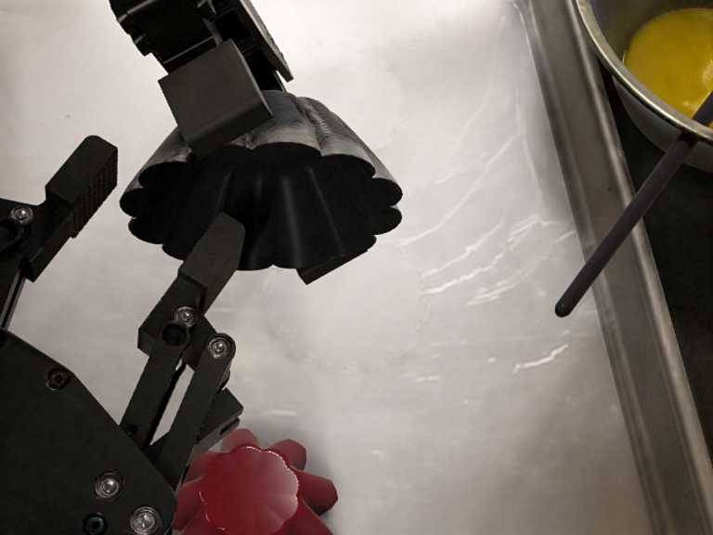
Camera-to-dark utensil at 661,172 range? Reply in plain English.
The camera is separated from the dark utensil at 661,172 by 50.8 centimeters.
How far away does the surface at 13,495 sit from the point where this was shot? Reply in plain English.
The distance between the lens and the surface at 13,495 is 27.2 centimeters.
Find the distance between the surface at 64,461 and the camera. Reply in plain English.
The surface at 64,461 appears at a camera distance of 27.7 centimeters.
Give the depth of the surface at 417,280 relative to the camera. Reply in plain English.
From the lens, the surface at 417,280 is about 55.4 centimeters away.
Which one is more distant from the lens: the surface at 66,177 or the surface at 475,289? Reply in plain English.
Between the surface at 66,177 and the surface at 475,289, the greater distance from the camera belongs to the surface at 475,289.
Could you estimate how far the surface at 498,379 is from the camera? Reply in plain English.
The image puts the surface at 498,379 at a depth of 53.5 centimeters.
dist the dark utensil at 661,172 to the surface at 498,379? Reply in plain English.
The dark utensil at 661,172 and the surface at 498,379 are 10.2 centimeters apart.
Depth estimate for the surface at 146,59, please. Reply in plain English.
The camera sees the surface at 146,59 at a depth of 59.6 centimeters.
